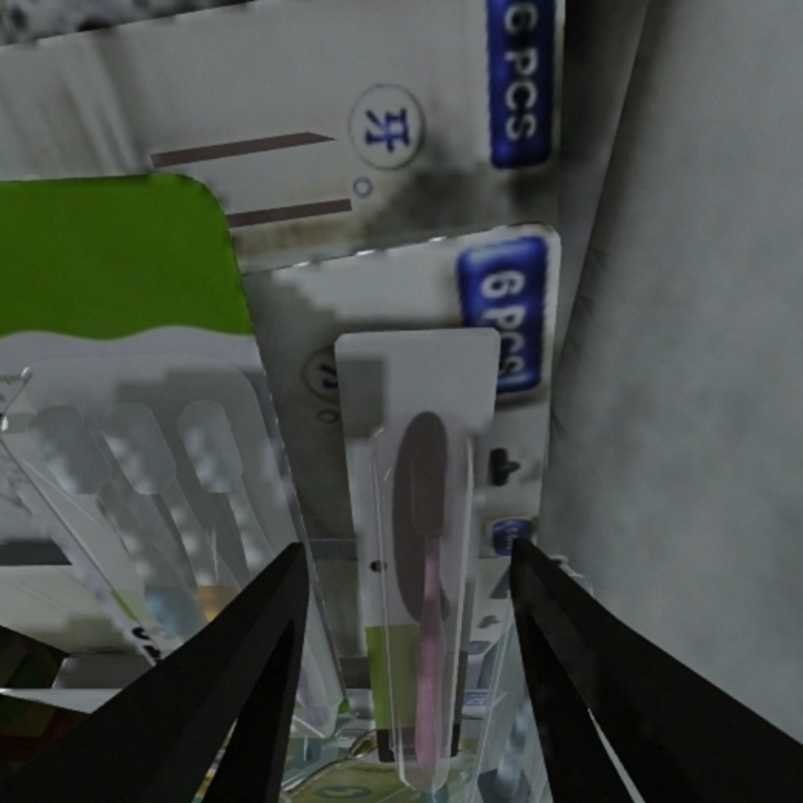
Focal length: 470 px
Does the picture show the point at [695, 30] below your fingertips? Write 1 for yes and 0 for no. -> 0
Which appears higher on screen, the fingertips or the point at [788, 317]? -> the point at [788, 317]
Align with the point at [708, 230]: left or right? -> right
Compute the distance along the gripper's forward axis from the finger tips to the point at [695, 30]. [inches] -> ~3.0 in
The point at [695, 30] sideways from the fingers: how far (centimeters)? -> 8.0 cm to the right
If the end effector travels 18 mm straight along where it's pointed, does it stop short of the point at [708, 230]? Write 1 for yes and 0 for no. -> 1
